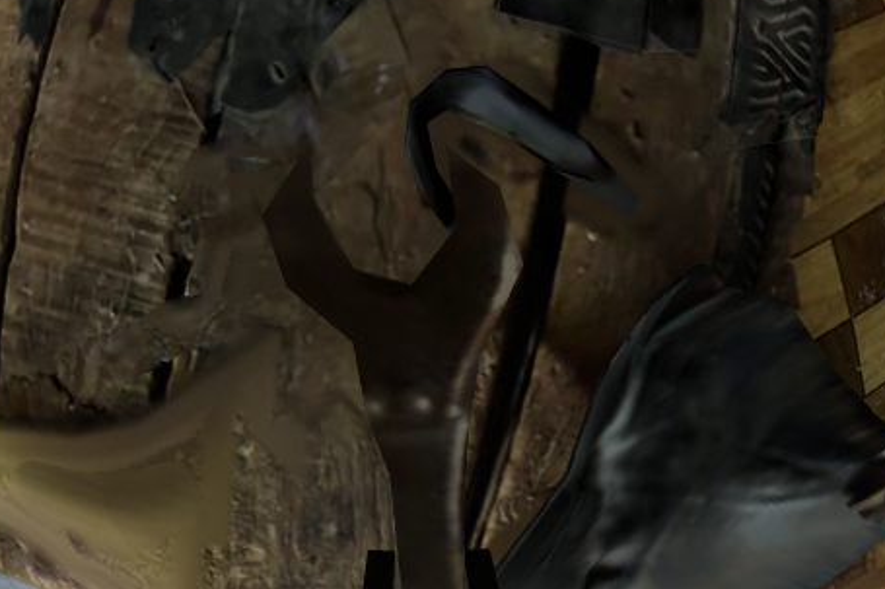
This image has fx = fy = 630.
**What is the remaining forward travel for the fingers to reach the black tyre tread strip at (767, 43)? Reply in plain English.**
Counting only the direction the gripper points, the black tyre tread strip at (767, 43) is ahead of the jaw tips by 93 millimetres.

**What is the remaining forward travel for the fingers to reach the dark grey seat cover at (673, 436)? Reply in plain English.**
Counting only the direction the gripper points, the dark grey seat cover at (673, 436) is ahead of the jaw tips by 92 millimetres.

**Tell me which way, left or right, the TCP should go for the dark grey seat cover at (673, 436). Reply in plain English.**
In the photo, the dark grey seat cover at (673, 436) is found to the right of the gripper.

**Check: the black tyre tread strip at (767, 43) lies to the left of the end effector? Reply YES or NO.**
NO

